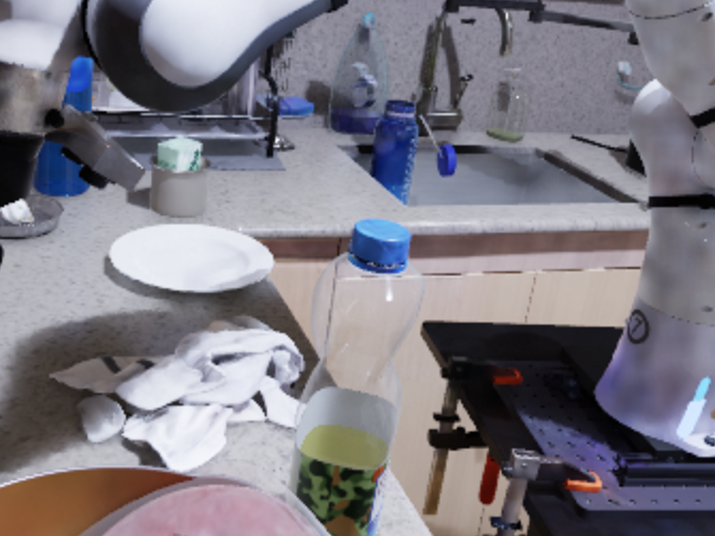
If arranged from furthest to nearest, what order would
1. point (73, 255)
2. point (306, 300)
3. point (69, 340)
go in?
point (306, 300) → point (73, 255) → point (69, 340)

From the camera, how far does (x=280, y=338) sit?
871mm

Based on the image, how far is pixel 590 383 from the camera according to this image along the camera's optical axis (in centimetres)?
110.1

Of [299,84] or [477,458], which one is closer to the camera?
[477,458]

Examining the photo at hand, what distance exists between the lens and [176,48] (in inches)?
19.78

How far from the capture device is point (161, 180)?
4.237ft

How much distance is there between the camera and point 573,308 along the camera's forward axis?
1.68 m

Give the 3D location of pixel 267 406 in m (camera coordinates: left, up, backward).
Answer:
(0.090, -0.139, -0.851)

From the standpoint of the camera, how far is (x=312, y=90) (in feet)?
6.26

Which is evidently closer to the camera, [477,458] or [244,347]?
[244,347]

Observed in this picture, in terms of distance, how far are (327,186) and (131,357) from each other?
72.0 cm

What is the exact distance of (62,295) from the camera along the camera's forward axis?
1.02 metres

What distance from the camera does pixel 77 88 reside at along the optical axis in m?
1.26

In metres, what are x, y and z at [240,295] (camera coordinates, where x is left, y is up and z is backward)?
(0.153, -0.036, -1.092)

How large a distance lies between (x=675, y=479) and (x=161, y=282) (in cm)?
63.4

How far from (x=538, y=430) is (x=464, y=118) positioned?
46.63 inches

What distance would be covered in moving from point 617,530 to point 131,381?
0.52 metres

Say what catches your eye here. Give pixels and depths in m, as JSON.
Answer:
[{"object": "white plate", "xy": [165, 261], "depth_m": 1.144}, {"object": "dish soap bottle", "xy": [346, 114], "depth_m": 1.893}, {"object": "black dish rack", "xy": [167, 127], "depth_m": 1.647}]
